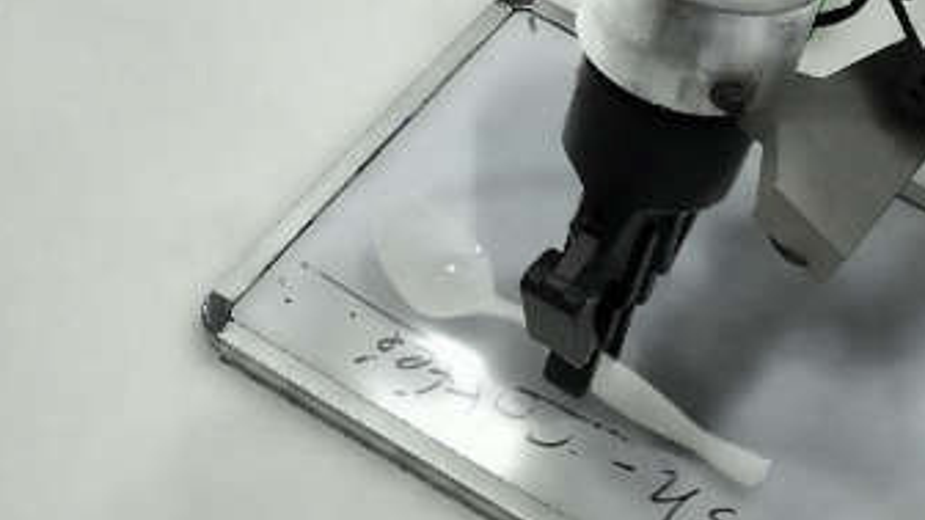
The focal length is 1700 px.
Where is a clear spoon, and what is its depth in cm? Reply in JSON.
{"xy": [439, 279], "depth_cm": 79.8}
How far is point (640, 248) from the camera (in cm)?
69.6
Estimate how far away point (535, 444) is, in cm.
76.9
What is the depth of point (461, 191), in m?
0.858
